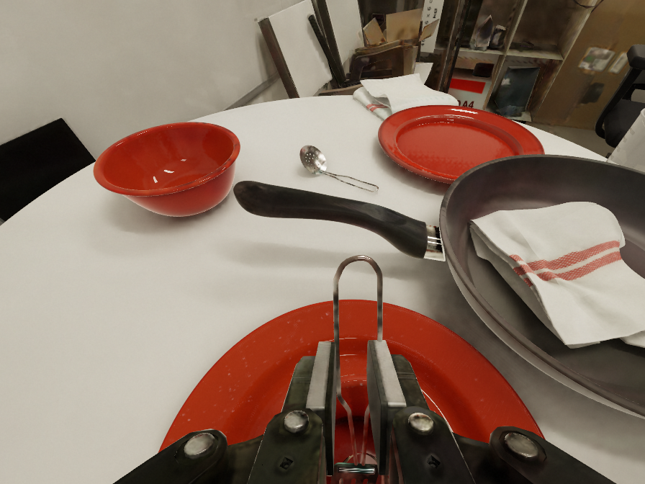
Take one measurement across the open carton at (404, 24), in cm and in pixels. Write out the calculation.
True size ~ 16.9 cm
Endpoints: (386, 27), (420, 23)
Size in the image = sqrt((420 - 386)**2 + (27 - 23)**2) = 34 px
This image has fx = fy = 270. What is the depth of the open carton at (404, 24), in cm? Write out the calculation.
Depth = focal length * true size / size in the image = 270 * 16.9 / 34 = 134.2 cm
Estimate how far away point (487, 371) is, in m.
0.206
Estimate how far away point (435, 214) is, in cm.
35.3
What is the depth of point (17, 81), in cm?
46.3
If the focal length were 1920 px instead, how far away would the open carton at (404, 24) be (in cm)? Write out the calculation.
Depth = focal length * true size / size in the image = 1920 * 16.9 / 34 = 954.4 cm
